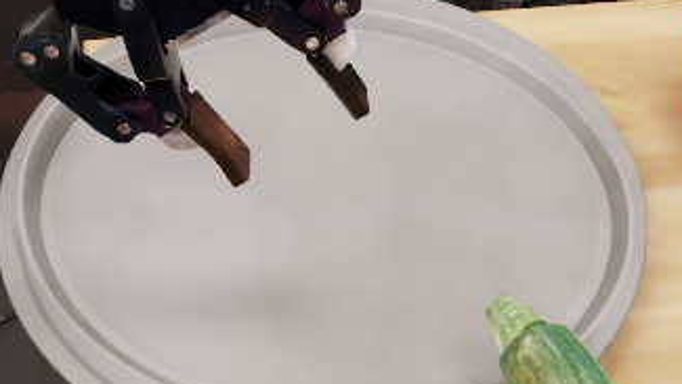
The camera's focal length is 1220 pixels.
Looking at this photo, what's the depth of the point at (x=307, y=332) (meters)? Round it. Answer: 0.57 m
Looking at this photo, what's the depth of the point at (x=510, y=215) (meters)? Round it. Answer: 0.63 m
Looking at this photo, what's the depth of the point at (x=233, y=278) (meters)? Round it. Answer: 0.59 m
Looking at this photo, what's the depth of the point at (x=139, y=370) (meters)? Round it. Answer: 0.54 m
Looking at this photo, what's the depth of the point at (x=198, y=273) (meters)? Round it. Answer: 0.59 m
Looking at this photo, what's the depth of the point at (x=68, y=326) (meters)? Round it. Answer: 0.55 m
